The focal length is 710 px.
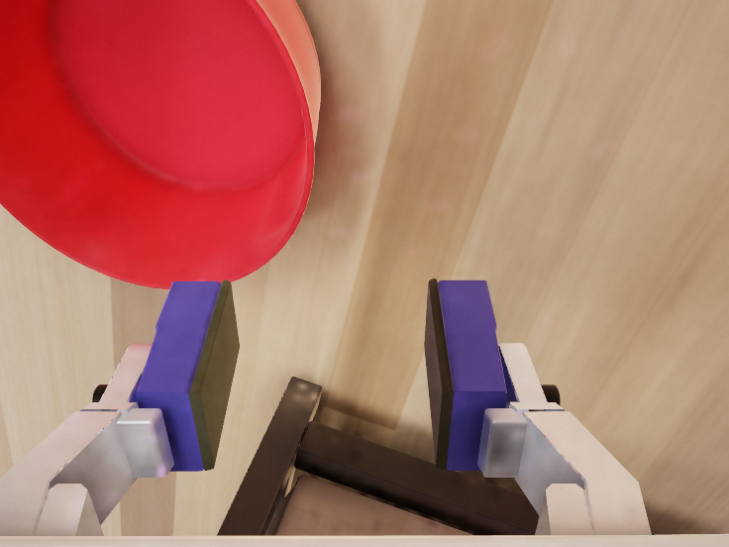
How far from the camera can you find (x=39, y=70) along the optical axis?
0.24 meters

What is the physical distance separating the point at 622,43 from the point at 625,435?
16.1 cm

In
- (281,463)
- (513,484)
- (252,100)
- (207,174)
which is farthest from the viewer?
(513,484)

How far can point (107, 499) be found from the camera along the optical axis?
0.12 metres

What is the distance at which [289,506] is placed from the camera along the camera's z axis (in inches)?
10.70

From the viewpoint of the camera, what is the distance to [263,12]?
169 millimetres

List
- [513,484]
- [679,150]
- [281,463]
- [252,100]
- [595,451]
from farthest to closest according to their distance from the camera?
[513,484] → [281,463] → [252,100] → [679,150] → [595,451]

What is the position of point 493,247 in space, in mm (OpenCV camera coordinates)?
(45, -9, 248)

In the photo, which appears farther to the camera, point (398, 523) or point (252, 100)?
point (398, 523)

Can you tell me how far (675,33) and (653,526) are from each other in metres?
0.22

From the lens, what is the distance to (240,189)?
0.25 metres

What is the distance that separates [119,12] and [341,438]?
7.09 inches

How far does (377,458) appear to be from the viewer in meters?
0.29

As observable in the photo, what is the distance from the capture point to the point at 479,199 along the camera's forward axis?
23.8 centimetres

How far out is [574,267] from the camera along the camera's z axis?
244mm

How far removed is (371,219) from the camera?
0.832 feet

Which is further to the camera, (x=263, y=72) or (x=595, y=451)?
(x=263, y=72)

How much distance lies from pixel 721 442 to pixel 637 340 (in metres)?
0.06

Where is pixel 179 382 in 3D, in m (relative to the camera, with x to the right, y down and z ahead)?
(-0.031, 0.019, 0.120)

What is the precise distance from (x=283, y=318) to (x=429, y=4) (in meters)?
0.14

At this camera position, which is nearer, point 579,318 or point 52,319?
point 579,318

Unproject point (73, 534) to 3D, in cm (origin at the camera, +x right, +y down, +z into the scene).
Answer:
(-4.0, 3.6, 9.6)

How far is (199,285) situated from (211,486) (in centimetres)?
27.0
